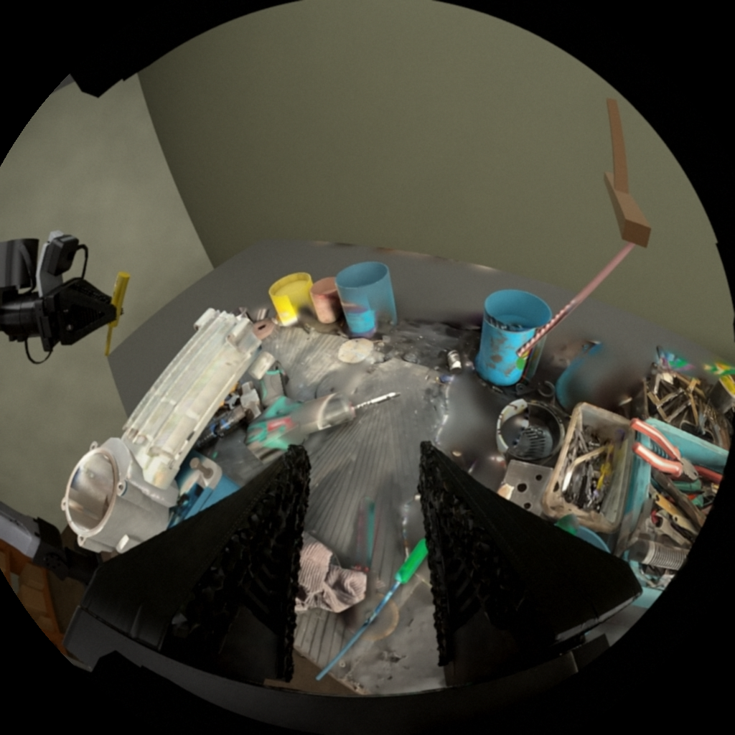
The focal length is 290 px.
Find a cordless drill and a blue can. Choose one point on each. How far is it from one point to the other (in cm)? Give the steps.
Cordless drill: at (268, 438), depth: about 40.6 cm
Blue can: at (367, 289), depth: about 49.8 cm
Gap in the image plane: about 28.5 cm
Depth gap = 49.8 - 40.6 = 9.2 cm
Straight-line distance = sqrt(gap in the image plane^2 + depth gap^2) = sqrt(28.5^2 + 9.2^2) = 29.9 cm
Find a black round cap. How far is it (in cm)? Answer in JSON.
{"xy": [533, 420], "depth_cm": 37.2}
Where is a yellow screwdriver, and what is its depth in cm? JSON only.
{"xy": [118, 296], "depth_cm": 23.7}
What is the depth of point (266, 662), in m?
0.04
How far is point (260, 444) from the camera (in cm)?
40.0
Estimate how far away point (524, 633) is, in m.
0.02
